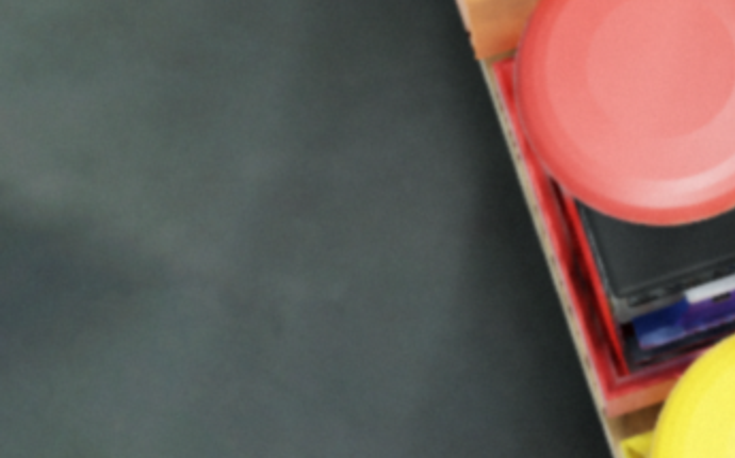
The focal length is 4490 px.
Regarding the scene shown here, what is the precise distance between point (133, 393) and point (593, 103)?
120 mm

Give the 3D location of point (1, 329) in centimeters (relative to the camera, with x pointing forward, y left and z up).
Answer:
(68.8, 5.6, -1.5)

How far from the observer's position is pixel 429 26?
692mm

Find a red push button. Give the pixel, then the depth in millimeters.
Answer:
[665,135], 591 millimeters

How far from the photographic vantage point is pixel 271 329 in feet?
2.247

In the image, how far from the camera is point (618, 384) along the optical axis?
0.639m

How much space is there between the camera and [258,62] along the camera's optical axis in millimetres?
692

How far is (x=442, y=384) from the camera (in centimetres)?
68.2

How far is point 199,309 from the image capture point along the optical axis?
68.6 centimetres

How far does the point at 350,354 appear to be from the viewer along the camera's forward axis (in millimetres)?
683

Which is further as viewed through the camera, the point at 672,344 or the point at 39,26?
the point at 39,26

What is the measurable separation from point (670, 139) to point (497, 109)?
0.091m

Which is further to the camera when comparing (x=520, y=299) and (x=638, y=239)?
(x=520, y=299)

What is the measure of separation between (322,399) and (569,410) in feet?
0.123

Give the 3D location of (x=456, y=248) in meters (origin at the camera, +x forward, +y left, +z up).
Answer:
(0.685, -0.014, -0.003)

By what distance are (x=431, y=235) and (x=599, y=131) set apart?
96mm

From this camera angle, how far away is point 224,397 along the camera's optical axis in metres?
0.684

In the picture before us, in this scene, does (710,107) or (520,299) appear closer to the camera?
(710,107)
